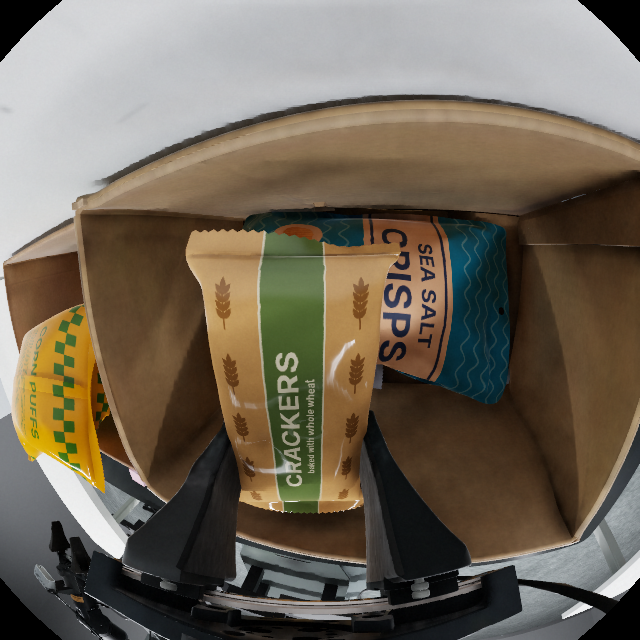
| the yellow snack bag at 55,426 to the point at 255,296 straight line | 20.5 cm. |
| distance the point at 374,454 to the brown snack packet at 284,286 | 6.5 cm. |
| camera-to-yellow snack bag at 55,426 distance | 13.2 cm. |
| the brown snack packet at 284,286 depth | 7.4 cm. |
